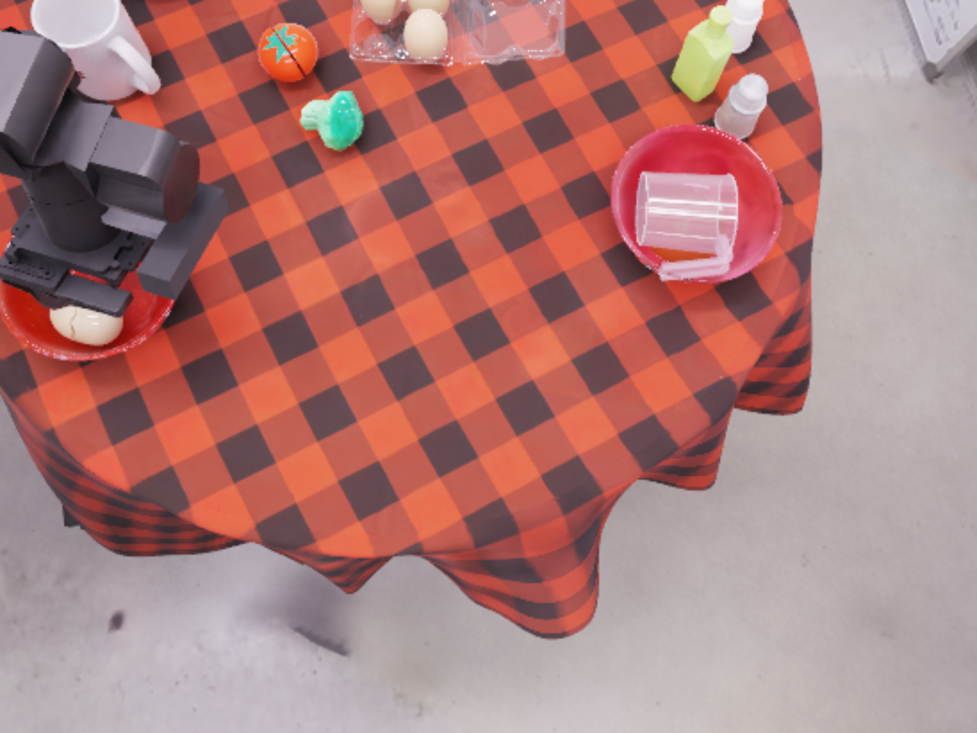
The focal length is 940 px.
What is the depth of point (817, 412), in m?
1.646
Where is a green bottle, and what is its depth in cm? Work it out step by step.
Pixel: (697, 61)
Opposite edges: (684, 42), (726, 62)
Size in pixels = sqrt((726 - 684)**2 + (62 - 42)**2) = 47 px
Actual size ~ 4.6 cm
Depth = focal length * actual size / size in pixels = 940 * 4.6 / 47 = 92.0 cm
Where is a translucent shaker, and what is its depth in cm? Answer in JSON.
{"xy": [744, 100], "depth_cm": 91.7}
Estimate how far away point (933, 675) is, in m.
1.515
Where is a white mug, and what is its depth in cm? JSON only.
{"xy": [88, 4], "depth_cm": 93.0}
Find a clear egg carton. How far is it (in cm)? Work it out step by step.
Pixel: (532, 6)
Opposite edges: (351, 21), (565, 15)
Size in pixels = sqrt((565 - 351)**2 + (21 - 15)**2) = 214 px
Actual size ~ 21.8 cm
Depth = focal length * actual size / size in pixels = 940 * 21.8 / 214 = 95.8 cm
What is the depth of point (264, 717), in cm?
145.4
